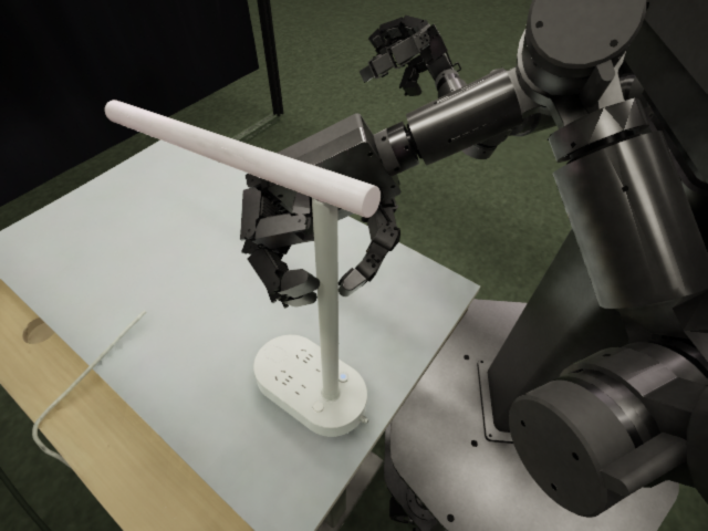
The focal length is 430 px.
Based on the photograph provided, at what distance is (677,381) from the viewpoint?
0.254 meters

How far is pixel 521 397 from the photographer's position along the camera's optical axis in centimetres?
27.4

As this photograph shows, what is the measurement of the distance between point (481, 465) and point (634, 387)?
65.3cm

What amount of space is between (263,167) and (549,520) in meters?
0.799

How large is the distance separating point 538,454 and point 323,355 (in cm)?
27.4

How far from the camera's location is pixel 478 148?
0.622m

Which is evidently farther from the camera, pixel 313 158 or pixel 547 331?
pixel 547 331

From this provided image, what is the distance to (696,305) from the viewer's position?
28.7 centimetres

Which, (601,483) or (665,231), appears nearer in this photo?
(601,483)

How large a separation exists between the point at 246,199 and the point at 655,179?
32.2cm

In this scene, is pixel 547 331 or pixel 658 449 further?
pixel 547 331

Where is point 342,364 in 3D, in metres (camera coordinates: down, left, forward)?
(0.142, 0.017, 0.612)

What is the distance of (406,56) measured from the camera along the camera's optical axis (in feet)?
2.344

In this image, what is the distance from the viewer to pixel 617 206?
0.283 meters

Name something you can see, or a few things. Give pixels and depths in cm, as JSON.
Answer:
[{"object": "white desk lamp", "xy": [341, 396], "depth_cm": 57.7}]

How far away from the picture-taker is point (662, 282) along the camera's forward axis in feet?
0.904

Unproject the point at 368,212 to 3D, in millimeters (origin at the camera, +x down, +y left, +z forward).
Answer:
(-39, -11, 315)

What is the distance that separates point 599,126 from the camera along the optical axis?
0.288 m
